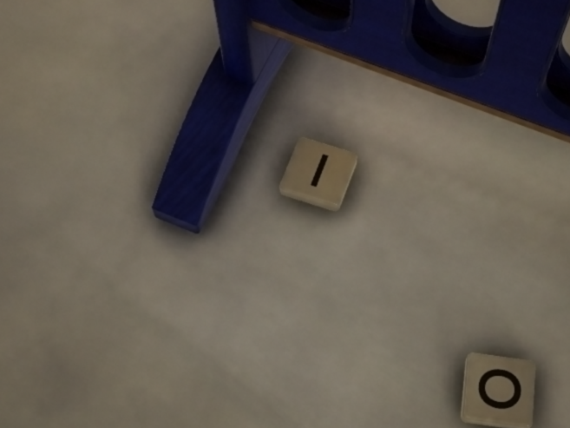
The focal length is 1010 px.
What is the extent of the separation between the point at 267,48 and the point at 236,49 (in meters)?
0.017

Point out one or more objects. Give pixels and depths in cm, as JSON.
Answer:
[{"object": "letter tile", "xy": [324, 180], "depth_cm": 29.8}]

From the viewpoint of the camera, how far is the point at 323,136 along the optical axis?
310 millimetres

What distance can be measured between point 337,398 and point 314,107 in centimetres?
9.3

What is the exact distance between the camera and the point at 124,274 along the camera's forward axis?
0.293 m

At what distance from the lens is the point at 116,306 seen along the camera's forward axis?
288 millimetres

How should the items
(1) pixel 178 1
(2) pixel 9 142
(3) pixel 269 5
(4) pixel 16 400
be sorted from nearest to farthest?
(3) pixel 269 5 < (4) pixel 16 400 < (2) pixel 9 142 < (1) pixel 178 1

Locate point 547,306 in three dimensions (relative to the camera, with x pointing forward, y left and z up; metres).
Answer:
(0.284, -0.075, -0.026)

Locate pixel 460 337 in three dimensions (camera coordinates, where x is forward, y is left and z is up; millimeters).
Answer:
(281, -49, -35)

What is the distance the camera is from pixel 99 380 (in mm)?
279

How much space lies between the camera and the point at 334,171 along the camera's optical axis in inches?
11.76

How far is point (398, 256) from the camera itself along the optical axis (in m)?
0.292

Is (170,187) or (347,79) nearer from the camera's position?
(170,187)

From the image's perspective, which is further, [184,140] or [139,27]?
[139,27]

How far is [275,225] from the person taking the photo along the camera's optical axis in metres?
0.298

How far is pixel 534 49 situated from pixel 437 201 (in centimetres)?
8.1

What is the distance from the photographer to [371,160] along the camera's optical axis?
30.6 cm

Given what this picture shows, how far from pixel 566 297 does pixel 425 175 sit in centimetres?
5.5
